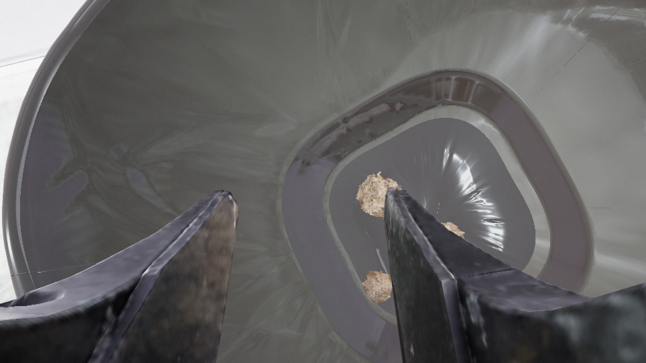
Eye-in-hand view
| the point at 36,63 camera range (inches) | 21.0 |
| estimated depth of the point at 205,238 (inches) | 4.6 |
| depth at the point at 434,250 (inches) | 3.8 |
